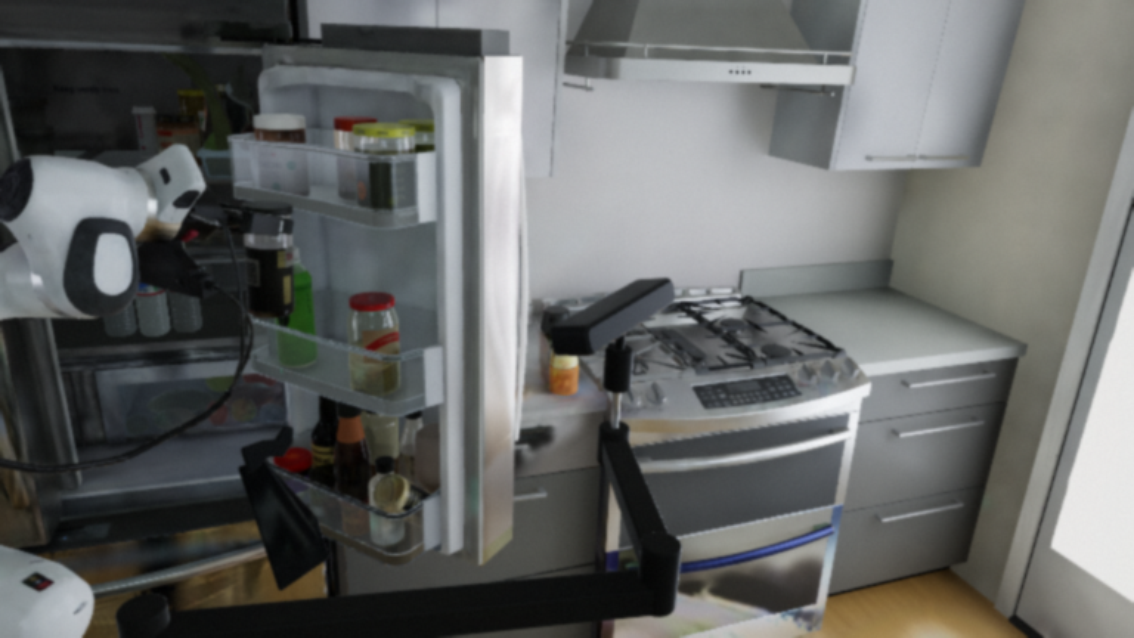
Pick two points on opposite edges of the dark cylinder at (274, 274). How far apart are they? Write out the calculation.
Physical size: about 6.6 cm
Endpoints: (245, 275), (293, 274)
Size in the image = sqrt((293 - 245)^2 + (275 - 274)^2) = 48 px
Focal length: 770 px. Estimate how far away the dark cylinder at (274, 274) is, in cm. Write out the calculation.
Distance = focal length * physical size / size in the image = 770 * 6.6 / 48 = 105.9 cm
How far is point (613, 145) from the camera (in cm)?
242.6
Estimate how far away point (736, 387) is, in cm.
204.5
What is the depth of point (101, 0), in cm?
122.5
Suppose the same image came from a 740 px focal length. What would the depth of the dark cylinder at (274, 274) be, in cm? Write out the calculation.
Distance = focal length * physical size / size in the image = 740 * 6.6 / 48 = 101.8 cm
